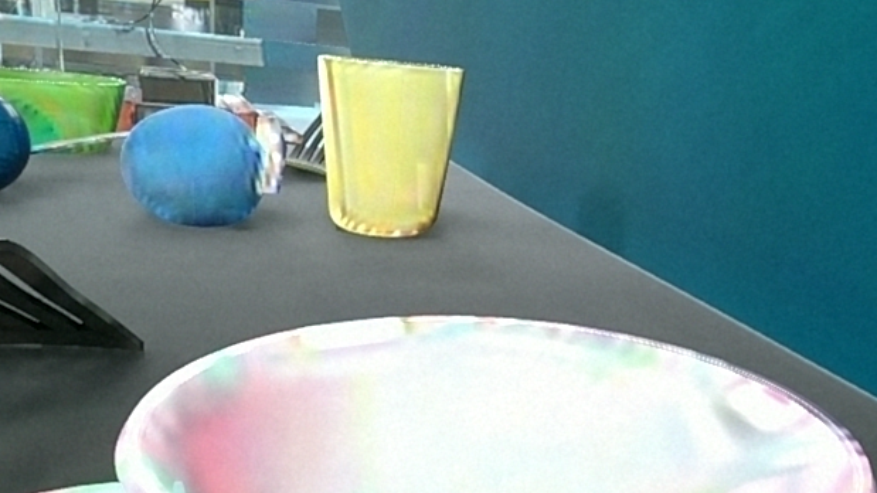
[request] How wide do my fingers need to spread to hold the yellow cup located at x=383, y=119?
a: 0.02 meters
b: 0.03 meters
c: 0.01 meters
d: 0.06 meters
[reply] d
[request] What size is the yellow cup located at x=383, y=119 along its longest edge?
a: 0.13 meters
b: 0.09 meters
[reply] b
[request] Give me the range from the camera to the yellow cup located at x=383, y=119.
a: 0.22 meters
b: 0.32 meters
c: 0.48 meters
[reply] c
